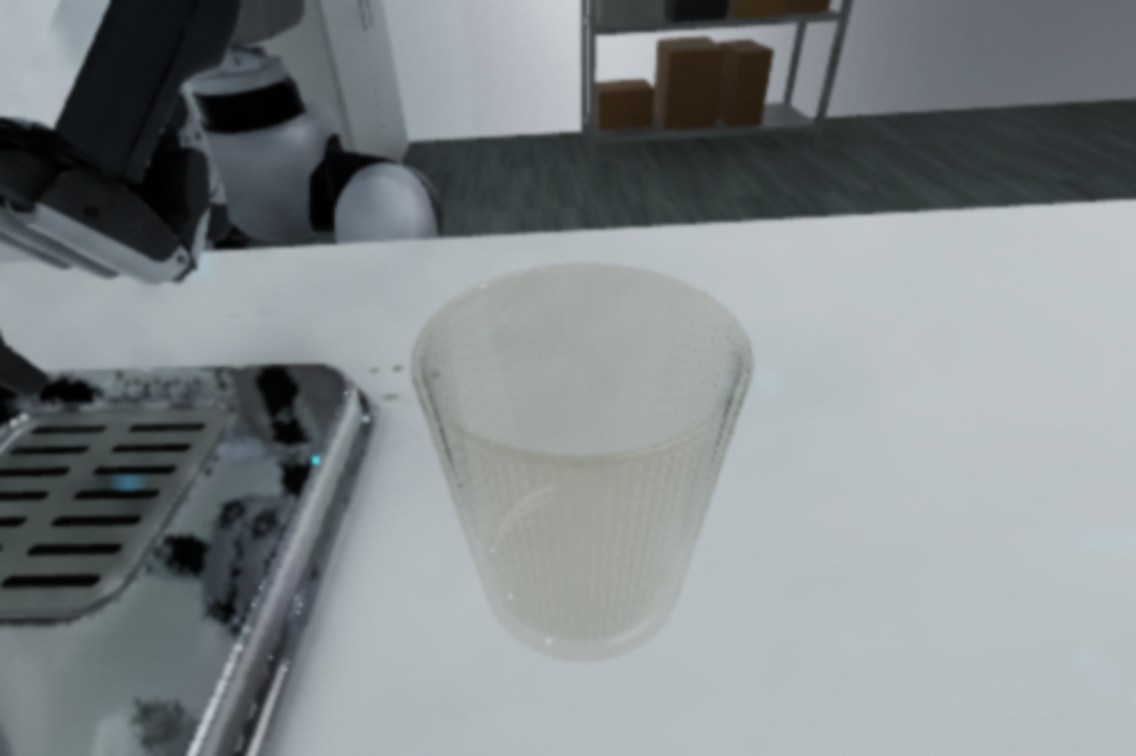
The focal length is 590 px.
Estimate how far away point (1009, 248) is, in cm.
39.2
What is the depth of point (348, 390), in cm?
27.1
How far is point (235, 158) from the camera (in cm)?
53.3
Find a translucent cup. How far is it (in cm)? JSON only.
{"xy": [590, 430], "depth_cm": 22.3}
